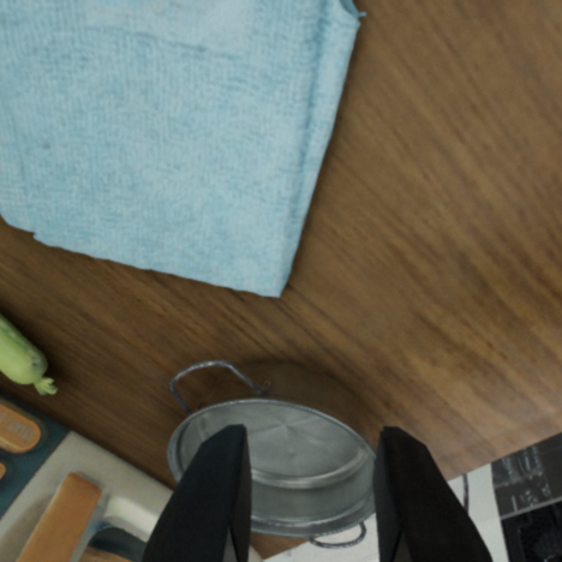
Find the left/right offset of the surface at (7, 388) relative to the tips of the gripper. Give it in centimeters. Return JSON. Positive means right.
=> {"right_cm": -16.3}
In this image, how far are the gripper's fingertips from the surface at (31, 341), in centimeters? Return JSON.
=> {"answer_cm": 16.8}
Relative to the hand, does the surface at (55, 21) fall on the left or right? Return JSON.
=> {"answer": "left"}
Tell me how much farther the gripper must advance to line up with the surface at (7, 388). Give it in centimeters. Return JSON.
=> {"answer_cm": 9.6}
